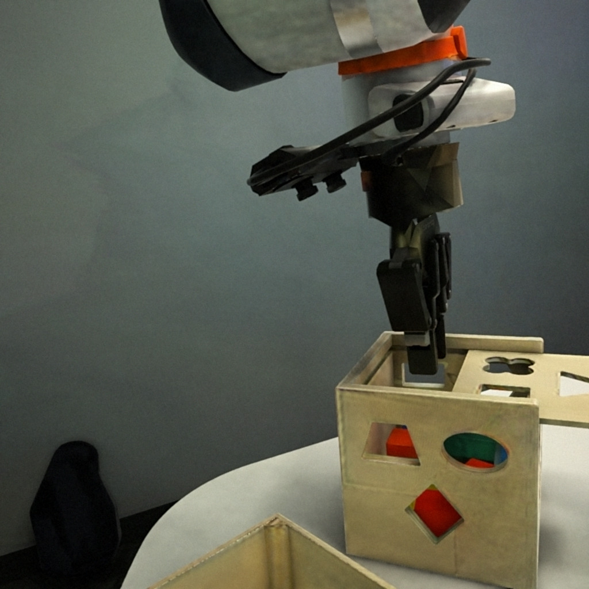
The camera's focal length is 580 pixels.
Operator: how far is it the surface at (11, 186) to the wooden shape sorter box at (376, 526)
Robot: It's about 1.306m.
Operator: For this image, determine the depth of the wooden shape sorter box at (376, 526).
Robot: I'd estimate 0.439m.
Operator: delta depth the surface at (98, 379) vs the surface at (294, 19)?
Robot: About 1.258m.
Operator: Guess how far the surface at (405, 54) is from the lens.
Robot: 0.379m, roughly.
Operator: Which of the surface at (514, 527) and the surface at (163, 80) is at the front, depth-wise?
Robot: The surface at (514, 527) is nearer.
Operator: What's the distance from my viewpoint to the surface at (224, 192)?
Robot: Roughly 1.635m from the viewpoint.
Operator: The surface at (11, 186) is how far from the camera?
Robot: The camera is 1.410m from the surface at (11, 186).
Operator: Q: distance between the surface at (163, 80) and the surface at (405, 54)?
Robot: Straight line: 1.275m.
